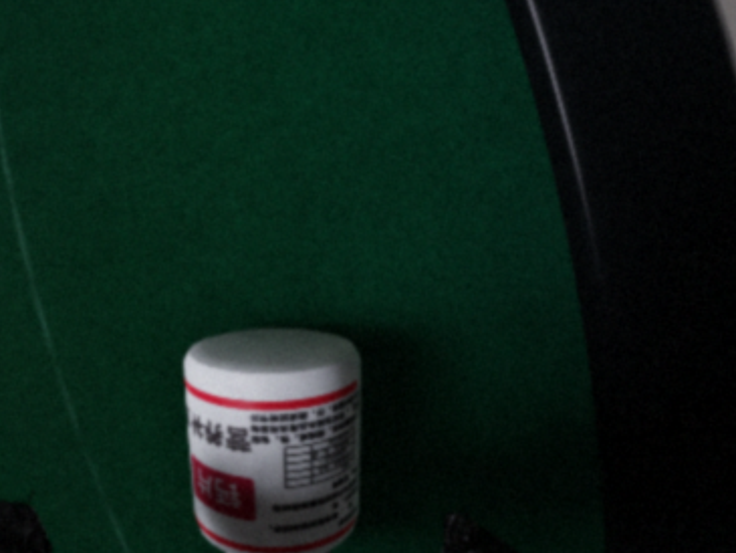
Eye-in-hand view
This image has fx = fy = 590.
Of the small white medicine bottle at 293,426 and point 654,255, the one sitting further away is point 654,255.
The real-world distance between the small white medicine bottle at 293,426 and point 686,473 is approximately 4.7 inches.
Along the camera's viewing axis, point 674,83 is 5.3 inches out.
